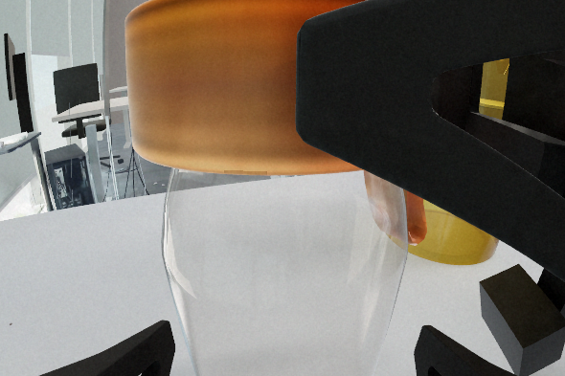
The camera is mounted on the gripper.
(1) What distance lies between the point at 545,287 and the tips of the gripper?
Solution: About 11.0cm straight-line.
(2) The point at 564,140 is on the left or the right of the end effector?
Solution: I'd say right.
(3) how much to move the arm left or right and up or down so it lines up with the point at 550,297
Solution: I'd say 10.9cm right and 0.7cm up.
